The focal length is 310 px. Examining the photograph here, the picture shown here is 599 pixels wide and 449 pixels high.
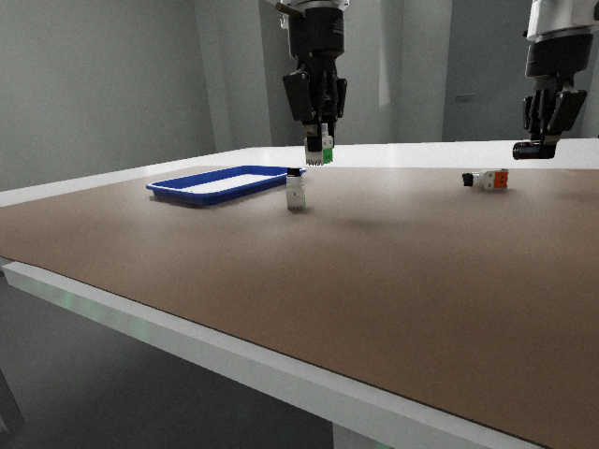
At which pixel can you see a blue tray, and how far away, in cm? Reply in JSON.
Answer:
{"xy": [228, 181], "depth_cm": 85.6}

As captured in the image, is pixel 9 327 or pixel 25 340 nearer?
pixel 25 340

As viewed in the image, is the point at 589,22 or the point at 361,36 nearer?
the point at 589,22

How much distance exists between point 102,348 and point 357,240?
57.86 inches

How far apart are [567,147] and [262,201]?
111.1cm

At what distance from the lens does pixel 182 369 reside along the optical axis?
4.011 ft

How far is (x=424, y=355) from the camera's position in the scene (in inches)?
7.72

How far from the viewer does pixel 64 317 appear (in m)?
1.631

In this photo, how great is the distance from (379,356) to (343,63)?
2.321 m

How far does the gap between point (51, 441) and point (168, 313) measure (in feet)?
3.738

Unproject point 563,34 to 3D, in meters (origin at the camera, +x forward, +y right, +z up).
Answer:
(0.437, 0.375, 0.270)

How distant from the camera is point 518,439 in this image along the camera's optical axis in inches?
5.71

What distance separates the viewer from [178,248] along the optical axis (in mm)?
403

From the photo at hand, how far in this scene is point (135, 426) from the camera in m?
0.999

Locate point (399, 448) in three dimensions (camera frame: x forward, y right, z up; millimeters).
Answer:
(169, 55, -123)

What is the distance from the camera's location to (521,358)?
0.188 m

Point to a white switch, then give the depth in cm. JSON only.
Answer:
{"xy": [328, 144], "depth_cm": 45.7}

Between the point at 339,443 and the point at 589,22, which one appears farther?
the point at 589,22

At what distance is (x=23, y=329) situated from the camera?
61.06 inches
